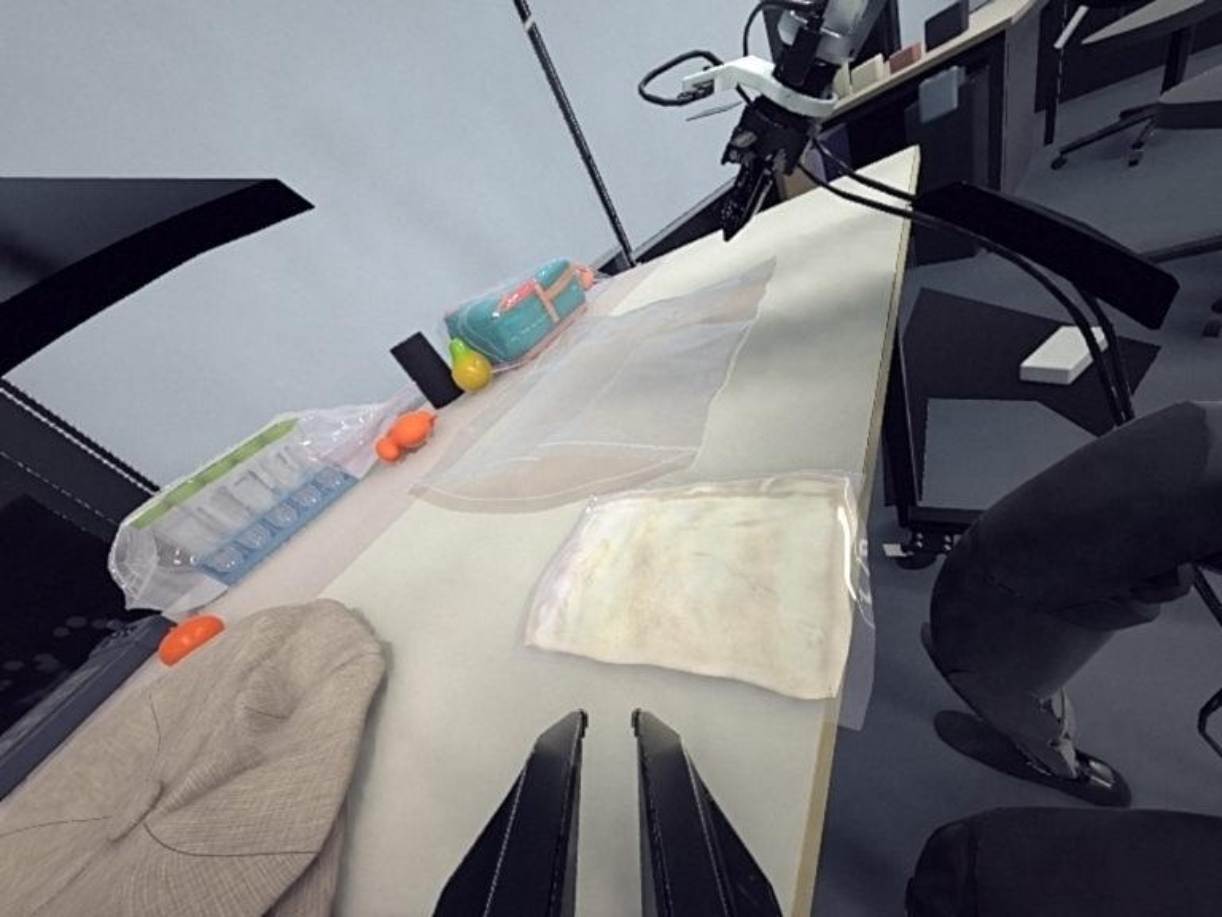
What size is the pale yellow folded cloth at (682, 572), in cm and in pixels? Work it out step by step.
Actual size ≈ 14.1 cm
Edges: (555, 552), (871, 603)
Apparent size = √((871 − 555)² + (603 − 552)²) = 320 px
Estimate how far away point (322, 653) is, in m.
0.225
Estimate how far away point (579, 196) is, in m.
1.354
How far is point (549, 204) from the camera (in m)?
1.261
